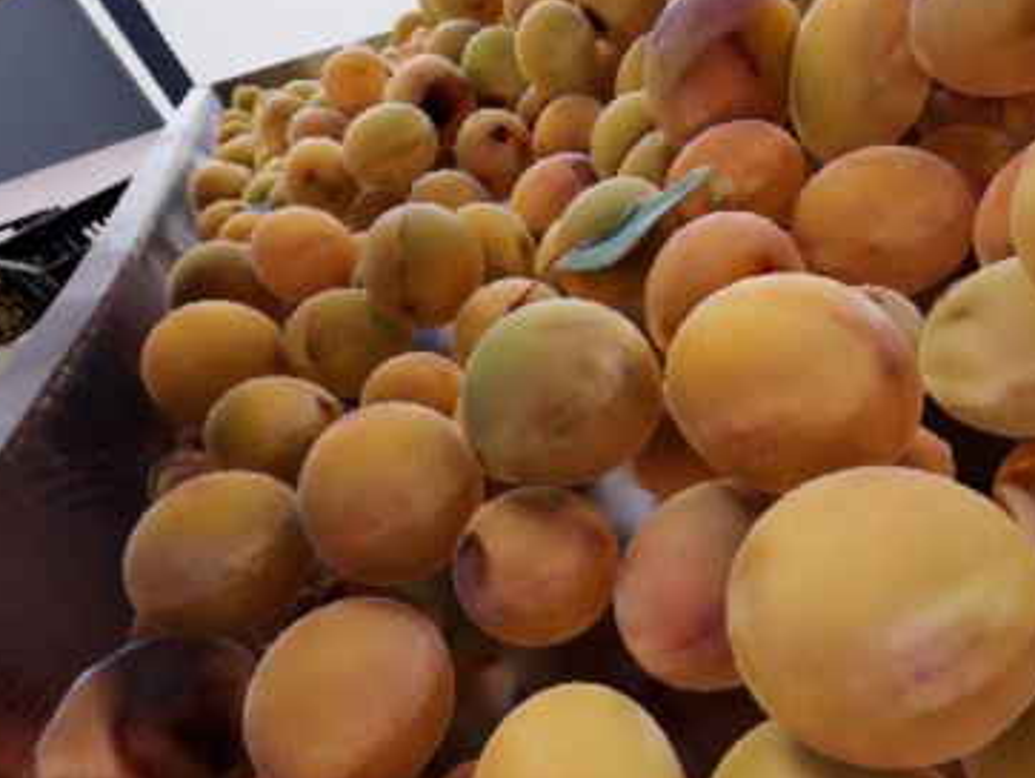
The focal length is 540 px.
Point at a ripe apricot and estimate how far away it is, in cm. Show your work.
Pixel: (355, 504)
Edge pixels: (345, 574), (432, 409)
Apparent size = √((432 − 345)² + (574 − 409)²) = 187 px
Real size ≈ 4.2 cm
Depth = focal length × real size / apparent size = 540 × 4.2 / 187 = 12.1 cm
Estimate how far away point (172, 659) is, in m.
0.113
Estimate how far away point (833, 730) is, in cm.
6.5
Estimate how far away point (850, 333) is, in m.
0.086
